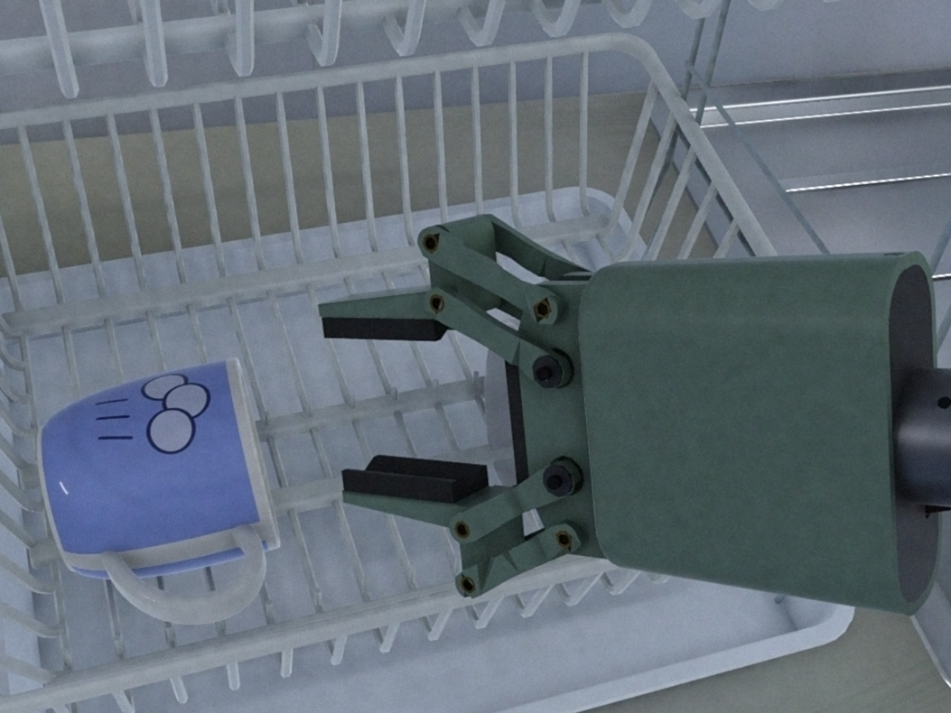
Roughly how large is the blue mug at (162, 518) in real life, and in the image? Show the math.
Real size ≈ 10.4 cm
Endpoints: (130, 380), (187, 624)
Size in the image = √((187 − 130)² + (624 − 380)²) = 251 px
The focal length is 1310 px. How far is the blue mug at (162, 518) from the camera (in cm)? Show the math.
Distance from the camera = focal length × real size ÷ size in the image = 1310 × 10.4 ÷ 251 = 54.3 cm
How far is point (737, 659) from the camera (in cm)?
59.0
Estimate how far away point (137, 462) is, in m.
0.52
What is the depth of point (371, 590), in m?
0.64
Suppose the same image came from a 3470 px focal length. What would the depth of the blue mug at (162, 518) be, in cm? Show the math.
Distance from the camera = focal length × real size ÷ size in the image = 3470 × 10.4 ÷ 251 = 143.8 cm
